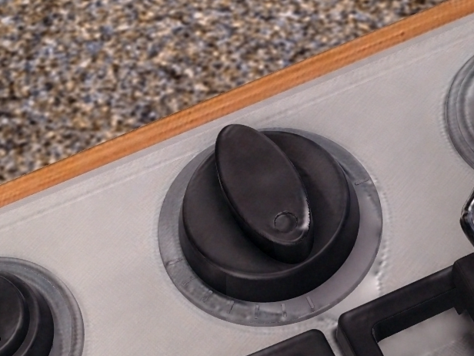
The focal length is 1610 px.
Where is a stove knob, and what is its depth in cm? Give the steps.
Pixel: (271, 226)
Edges: (185, 189), (353, 245)
Size in the image = sqrt((353 - 185)^2 + (245 - 189)^2) = 177 px
Real size ≈ 4.6 cm
Distance from the camera = focal length * real size / size in the image = 1610 * 4.6 / 177 = 41.8 cm
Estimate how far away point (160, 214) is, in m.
0.428
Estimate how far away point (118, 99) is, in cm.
111.5
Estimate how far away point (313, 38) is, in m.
1.128
